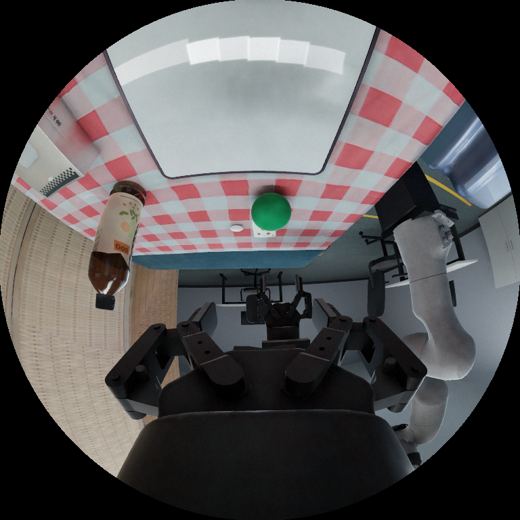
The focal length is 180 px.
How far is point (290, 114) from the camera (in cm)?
13.7
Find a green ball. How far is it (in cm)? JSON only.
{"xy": [263, 211], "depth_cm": 25.0}
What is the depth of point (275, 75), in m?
0.10
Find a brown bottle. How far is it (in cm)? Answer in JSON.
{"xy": [127, 213], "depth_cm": 19.7}
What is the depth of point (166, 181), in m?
0.23
